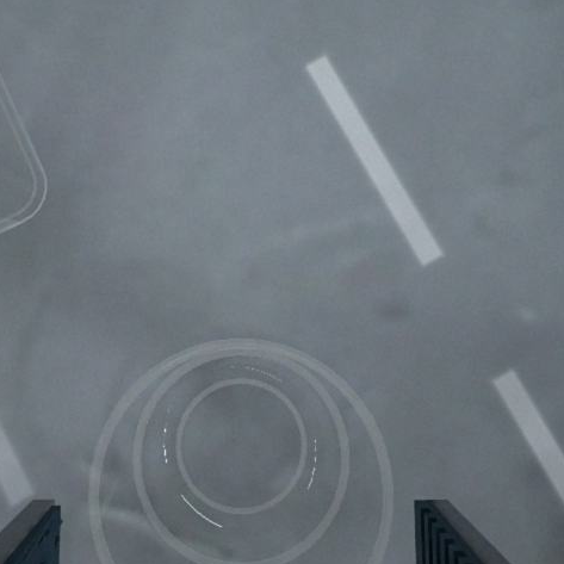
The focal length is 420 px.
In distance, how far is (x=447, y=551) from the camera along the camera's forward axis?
0.329ft

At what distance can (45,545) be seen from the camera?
0.322 ft

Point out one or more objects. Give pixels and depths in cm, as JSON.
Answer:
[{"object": "small clear glass", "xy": [297, 532], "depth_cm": 15.0}]

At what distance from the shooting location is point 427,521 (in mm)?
108

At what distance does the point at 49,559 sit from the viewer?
0.100m

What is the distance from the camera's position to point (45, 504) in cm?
10.4

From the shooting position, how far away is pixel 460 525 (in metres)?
0.106

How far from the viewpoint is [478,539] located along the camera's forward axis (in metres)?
0.101

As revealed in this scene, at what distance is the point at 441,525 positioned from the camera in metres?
0.105

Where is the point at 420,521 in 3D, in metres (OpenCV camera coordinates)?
(0.032, 0.058, 0.113)

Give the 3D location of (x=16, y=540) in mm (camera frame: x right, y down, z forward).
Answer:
(-58, 55, 90)

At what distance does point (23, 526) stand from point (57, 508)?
10mm
